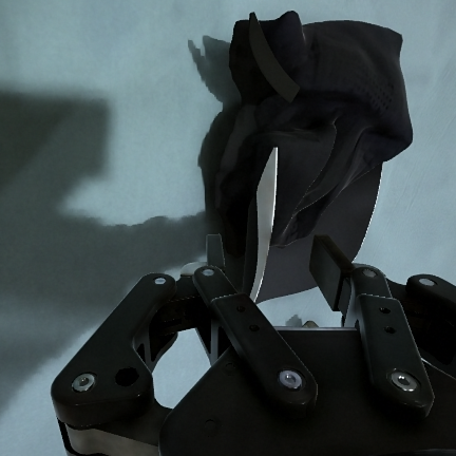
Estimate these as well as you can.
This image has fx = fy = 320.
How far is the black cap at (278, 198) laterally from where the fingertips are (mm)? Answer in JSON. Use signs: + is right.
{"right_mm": 15}
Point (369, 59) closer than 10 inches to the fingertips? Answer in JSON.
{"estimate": true}
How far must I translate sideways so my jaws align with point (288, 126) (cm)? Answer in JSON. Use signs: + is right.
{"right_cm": 1.9}
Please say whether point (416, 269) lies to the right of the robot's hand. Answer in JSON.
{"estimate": true}
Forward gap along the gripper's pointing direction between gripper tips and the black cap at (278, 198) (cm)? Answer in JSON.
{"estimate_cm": 4.5}
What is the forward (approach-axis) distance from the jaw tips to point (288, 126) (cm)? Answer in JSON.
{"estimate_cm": 5.4}
